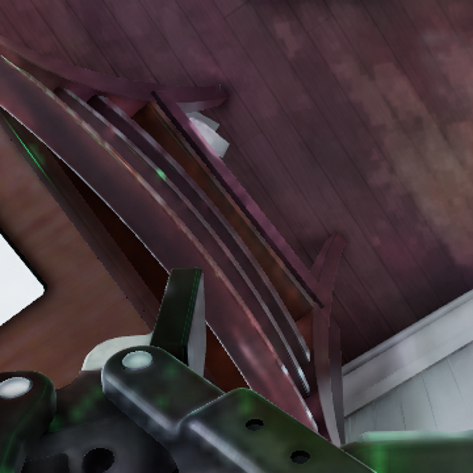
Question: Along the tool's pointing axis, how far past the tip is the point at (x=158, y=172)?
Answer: 16.1in.

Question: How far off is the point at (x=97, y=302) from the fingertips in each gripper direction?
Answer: 6.6in left, 7.3in down, 13.5in forward.

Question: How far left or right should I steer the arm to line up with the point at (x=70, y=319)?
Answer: 7.6in left.

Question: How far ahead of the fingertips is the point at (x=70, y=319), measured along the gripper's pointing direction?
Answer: 13.5in.

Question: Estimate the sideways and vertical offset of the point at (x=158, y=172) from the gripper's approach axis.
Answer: 4.7in left, 3.8in down.

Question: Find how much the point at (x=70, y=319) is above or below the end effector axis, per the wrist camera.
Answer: 7.9in down.

